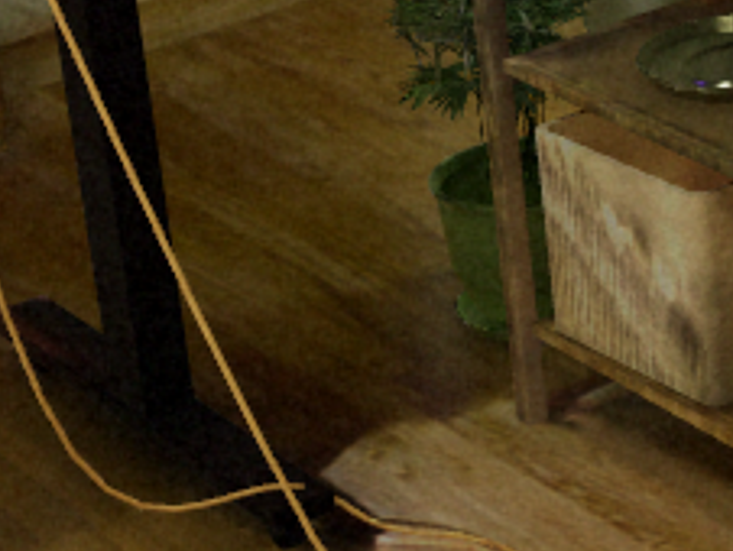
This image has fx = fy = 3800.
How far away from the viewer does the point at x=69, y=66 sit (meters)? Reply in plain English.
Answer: Depth: 3.94m.
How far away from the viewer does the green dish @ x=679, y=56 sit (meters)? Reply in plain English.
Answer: Depth: 3.86m.
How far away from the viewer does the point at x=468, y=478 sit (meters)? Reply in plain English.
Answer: Depth: 4.00m.
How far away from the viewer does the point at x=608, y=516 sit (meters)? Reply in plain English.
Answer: Depth: 3.89m.
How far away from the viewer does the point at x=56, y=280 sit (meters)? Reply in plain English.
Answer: Depth: 4.59m.
